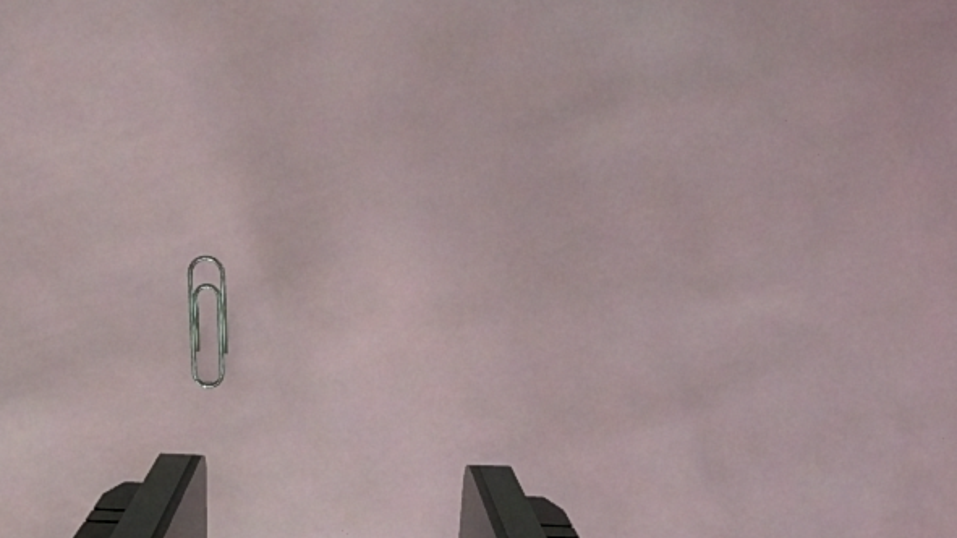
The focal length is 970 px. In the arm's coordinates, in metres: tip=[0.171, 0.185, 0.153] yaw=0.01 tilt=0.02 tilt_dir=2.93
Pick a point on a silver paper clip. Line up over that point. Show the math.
Silver paper clip: at (193, 297)
Where the gripper would land: (343, 413)
Error right in the picture ≈ -0.032 m
Error up in the picture ≈ 0.024 m
Picture right, in the arm's axes = (cos(yaw), sin(yaw)) = (cos(0.01), sin(0.01)) = (1.000, 0.010)
Picture up, in the arm's axes = (-sin(yaw), cos(yaw)) = (-0.010, 1.000)
Move = error right * picture right + error up * picture up = -0.032 * (1.000, 0.010) + 0.024 * (-0.010, 1.000) = (-0.032, 0.024) m
Target = tip + move = (0.171, 0.185) + (-0.032, 0.024) = (0.139, 0.209) m
Distance to move = sqrt((-0.032)^2 + 0.024^2) = 0.040 m
Lined up before the move (within 0.02 m)? 0.040 >= 0.02, so no
